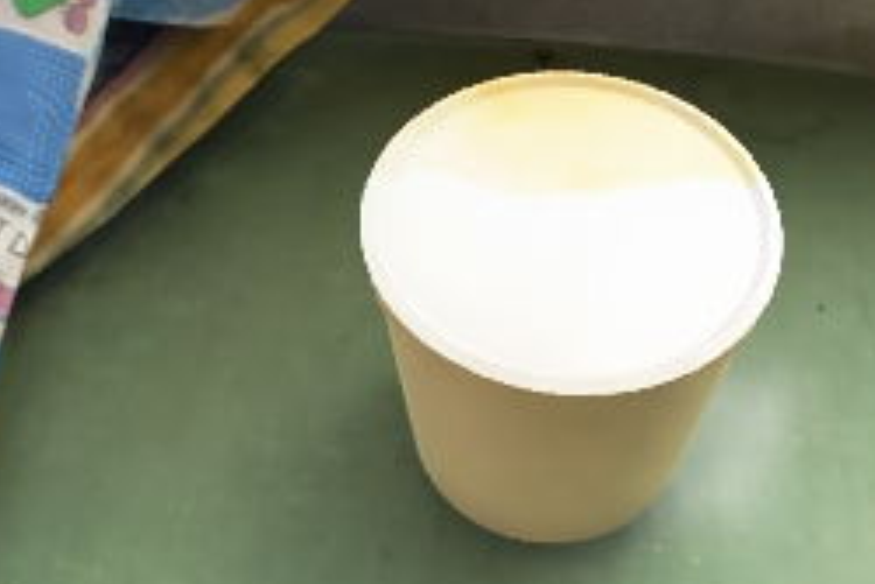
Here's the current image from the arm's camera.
| the cream tub at pixel column 488, row 246 width, estimated | 3.1 inches |
| the cream tub at pixel column 488, row 246 z distance from camera | 5.6 inches |
| the cream tub at pixel column 488, row 246 maximum length | 4.4 inches |
